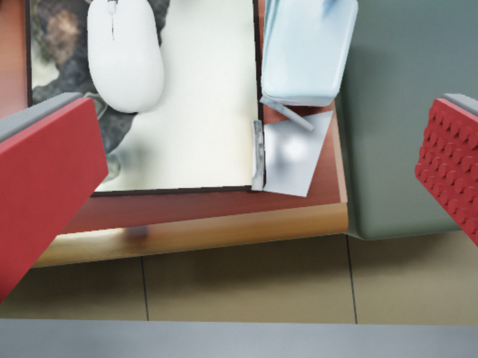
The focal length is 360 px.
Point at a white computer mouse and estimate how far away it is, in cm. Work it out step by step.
Pixel: (134, 71)
Endpoints: (88, 57), (158, 45)
Size in pixels = sqrt((158 - 88)**2 + (57 - 45)**2) = 71 px
Real size ~ 5.7 cm
Depth = focal length * real size / size in pixels = 360 * 5.7 / 71 = 28.9 cm
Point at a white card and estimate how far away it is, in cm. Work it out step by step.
Pixel: (288, 146)
Endpoints: (265, 145), (319, 153)
Size in pixels = sqrt((319 - 265)**2 + (153 - 145)**2) = 55 px
Real size ~ 4.8 cm
Depth = focal length * real size / size in pixels = 360 * 4.8 / 55 = 31.4 cm
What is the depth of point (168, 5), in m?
0.319
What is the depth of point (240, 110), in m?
0.316
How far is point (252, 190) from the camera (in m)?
0.315
